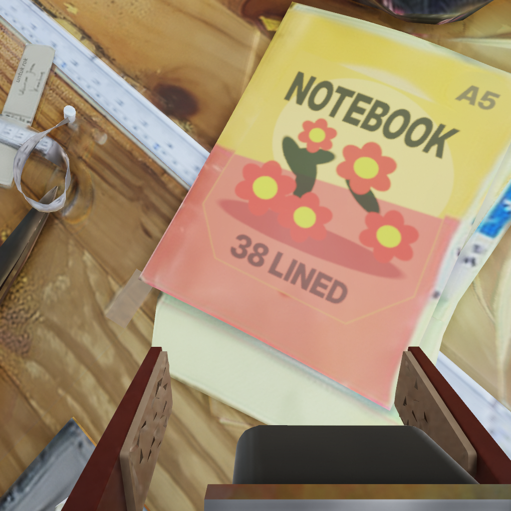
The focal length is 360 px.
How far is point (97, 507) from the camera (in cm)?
7.0
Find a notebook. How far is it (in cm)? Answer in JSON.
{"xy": [363, 263], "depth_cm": 20.7}
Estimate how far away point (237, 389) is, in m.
0.210
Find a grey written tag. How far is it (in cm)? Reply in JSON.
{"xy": [18, 105], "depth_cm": 26.8}
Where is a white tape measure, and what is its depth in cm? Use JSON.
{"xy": [40, 144], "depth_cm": 25.5}
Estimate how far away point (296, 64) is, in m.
0.236
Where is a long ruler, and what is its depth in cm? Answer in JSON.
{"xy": [177, 159], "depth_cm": 24.4}
